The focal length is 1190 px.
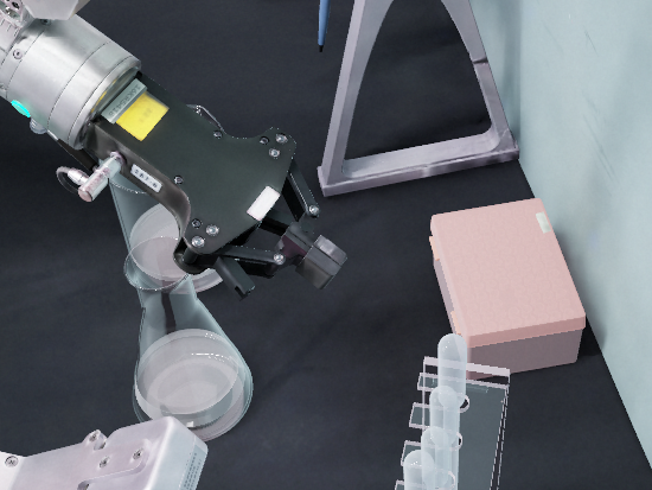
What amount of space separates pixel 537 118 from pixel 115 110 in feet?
1.335

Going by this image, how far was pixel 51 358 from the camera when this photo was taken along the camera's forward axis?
880 millimetres

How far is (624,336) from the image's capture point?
0.790 meters

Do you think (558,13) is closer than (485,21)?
Yes

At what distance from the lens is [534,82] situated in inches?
35.12

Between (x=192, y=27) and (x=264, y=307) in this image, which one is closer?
(x=264, y=307)

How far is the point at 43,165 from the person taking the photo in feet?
3.338

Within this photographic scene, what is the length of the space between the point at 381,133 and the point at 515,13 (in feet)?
0.546

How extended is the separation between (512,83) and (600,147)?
8.28 inches

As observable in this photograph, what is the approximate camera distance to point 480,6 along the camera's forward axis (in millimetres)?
1018

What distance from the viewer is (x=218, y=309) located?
0.900 metres

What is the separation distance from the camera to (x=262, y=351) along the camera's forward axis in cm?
87.1

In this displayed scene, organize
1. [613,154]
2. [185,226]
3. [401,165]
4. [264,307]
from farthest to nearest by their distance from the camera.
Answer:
[401,165]
[264,307]
[613,154]
[185,226]

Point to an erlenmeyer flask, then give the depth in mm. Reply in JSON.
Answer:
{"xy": [180, 357], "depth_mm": 770}

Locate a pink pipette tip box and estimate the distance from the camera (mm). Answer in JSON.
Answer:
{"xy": [500, 319], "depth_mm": 806}

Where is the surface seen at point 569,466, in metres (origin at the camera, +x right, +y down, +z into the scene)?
(0.162, 0.148, 0.791)

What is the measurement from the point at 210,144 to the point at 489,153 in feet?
1.353

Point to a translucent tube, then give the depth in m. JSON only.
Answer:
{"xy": [452, 347], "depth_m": 0.575}

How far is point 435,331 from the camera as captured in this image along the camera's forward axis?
872mm

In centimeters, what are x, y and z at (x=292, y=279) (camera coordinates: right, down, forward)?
(-2.6, 2.7, 91.5)
